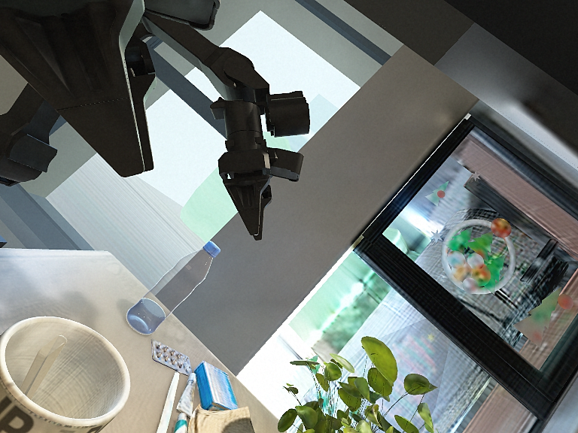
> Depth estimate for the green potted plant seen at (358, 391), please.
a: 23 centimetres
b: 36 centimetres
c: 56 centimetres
b
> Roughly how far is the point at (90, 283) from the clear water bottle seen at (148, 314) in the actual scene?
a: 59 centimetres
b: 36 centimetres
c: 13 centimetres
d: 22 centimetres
c
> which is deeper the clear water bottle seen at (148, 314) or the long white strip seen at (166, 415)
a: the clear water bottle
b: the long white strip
a
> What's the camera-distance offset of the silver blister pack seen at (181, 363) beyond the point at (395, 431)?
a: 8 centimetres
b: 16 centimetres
b
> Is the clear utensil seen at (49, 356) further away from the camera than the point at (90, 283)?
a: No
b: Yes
a
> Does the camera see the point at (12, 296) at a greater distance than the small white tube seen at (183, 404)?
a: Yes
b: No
b
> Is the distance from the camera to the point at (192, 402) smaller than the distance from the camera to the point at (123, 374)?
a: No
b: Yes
a
